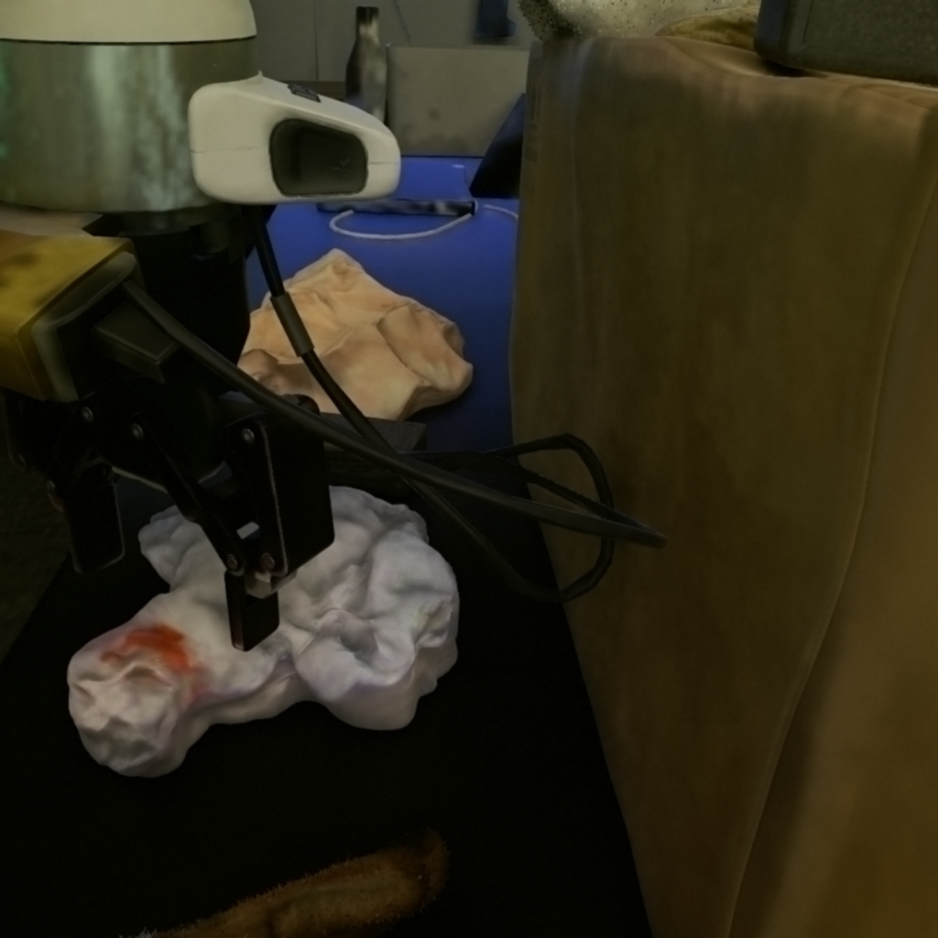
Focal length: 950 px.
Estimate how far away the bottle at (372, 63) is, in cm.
168.6
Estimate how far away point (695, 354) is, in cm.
27.9
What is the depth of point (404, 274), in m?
1.079
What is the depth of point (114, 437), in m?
0.354
